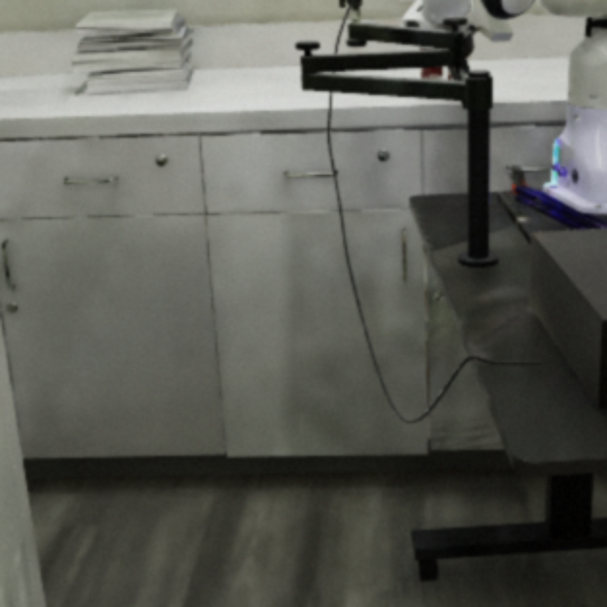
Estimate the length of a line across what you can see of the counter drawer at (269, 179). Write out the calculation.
Physical span ≈ 16.2 cm
Edge pixels: (268, 132), (270, 211)
Apparent span = √((270 − 268)² + (211 − 132)²) = 79 px
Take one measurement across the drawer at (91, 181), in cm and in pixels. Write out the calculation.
Physical span ≈ 15.9 cm
Edge pixels: (90, 138), (92, 215)
Apparent span = √((92 − 90)² + (215 − 138)²) = 77 px
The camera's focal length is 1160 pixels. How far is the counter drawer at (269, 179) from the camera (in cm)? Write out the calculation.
Distance = focal length × physical span / apparent span = 1160 × 16.2 / 79 = 237.9 cm
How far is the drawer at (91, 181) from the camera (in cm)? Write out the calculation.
Distance = focal length × physical span / apparent span = 1160 × 15.9 / 77 = 239.5 cm
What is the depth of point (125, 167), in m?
2.353
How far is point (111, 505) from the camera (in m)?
2.576
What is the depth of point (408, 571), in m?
2.288
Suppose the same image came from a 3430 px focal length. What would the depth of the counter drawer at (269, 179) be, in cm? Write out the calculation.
Distance = focal length × physical span / apparent span = 3430 × 16.2 / 79 = 703.4 cm
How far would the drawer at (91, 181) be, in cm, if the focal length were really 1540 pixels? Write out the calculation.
Distance = focal length × physical span / apparent span = 1540 × 15.9 / 77 = 318.0 cm
